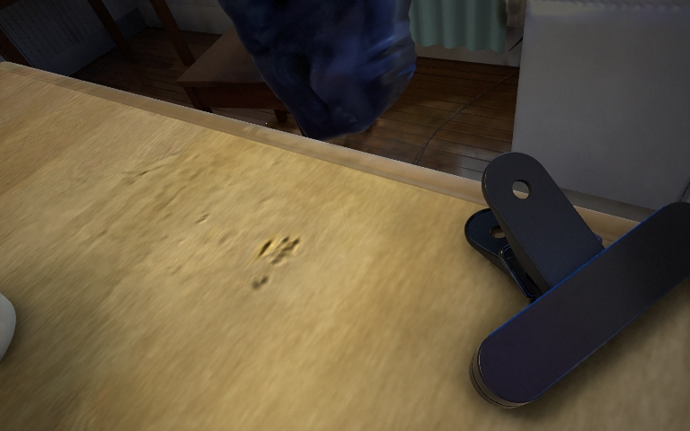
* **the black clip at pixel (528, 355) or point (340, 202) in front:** The black clip at pixel (528, 355).
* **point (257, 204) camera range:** 19.1 cm.
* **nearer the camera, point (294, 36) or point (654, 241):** Point (654, 241).
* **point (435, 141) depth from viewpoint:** 156.5 cm.
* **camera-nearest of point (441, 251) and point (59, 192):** Point (441, 251).
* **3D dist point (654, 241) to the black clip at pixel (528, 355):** 5.2 cm.
